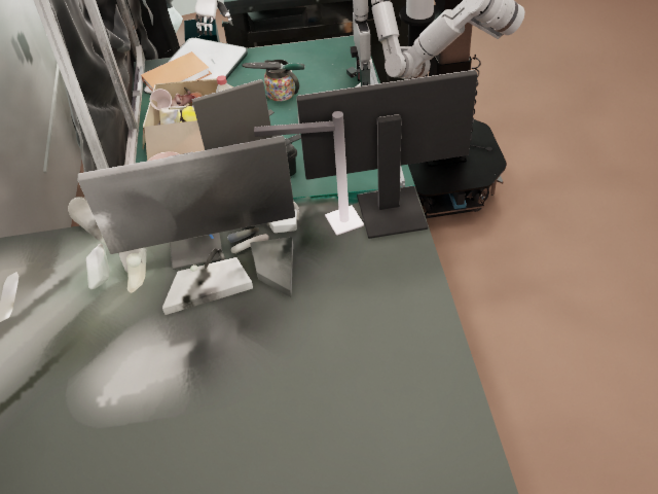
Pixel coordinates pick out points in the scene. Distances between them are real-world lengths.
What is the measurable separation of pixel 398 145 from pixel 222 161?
54.4 cm

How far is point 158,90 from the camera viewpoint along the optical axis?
2.69 m

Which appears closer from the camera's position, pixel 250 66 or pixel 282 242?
pixel 282 242

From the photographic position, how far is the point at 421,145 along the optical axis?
2241mm

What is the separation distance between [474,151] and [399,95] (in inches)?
50.61

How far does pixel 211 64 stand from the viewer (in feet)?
9.85

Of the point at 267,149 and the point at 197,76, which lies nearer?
the point at 267,149

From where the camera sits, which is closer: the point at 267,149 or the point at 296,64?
the point at 267,149

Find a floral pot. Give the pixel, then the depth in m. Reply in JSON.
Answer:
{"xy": [273, 86], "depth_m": 2.776}

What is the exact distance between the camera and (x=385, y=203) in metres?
2.37

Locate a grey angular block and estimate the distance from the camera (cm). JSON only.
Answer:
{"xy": [280, 258], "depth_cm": 223.9}

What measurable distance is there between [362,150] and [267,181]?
0.32 metres

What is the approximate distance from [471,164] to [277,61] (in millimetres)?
1010

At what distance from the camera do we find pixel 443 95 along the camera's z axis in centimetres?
211.0

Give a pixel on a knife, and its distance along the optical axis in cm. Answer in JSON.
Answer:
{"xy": [250, 65], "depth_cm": 278.1}

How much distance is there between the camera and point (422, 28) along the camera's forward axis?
3.21m

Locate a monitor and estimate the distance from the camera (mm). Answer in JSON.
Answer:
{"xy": [208, 186], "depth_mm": 2083}

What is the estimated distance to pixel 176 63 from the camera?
2977mm

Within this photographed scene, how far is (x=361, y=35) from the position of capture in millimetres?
2591

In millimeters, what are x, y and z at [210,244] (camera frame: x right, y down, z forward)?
(-387, -8, 2335)

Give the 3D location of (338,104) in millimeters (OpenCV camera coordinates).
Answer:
(28, -412, 2075)
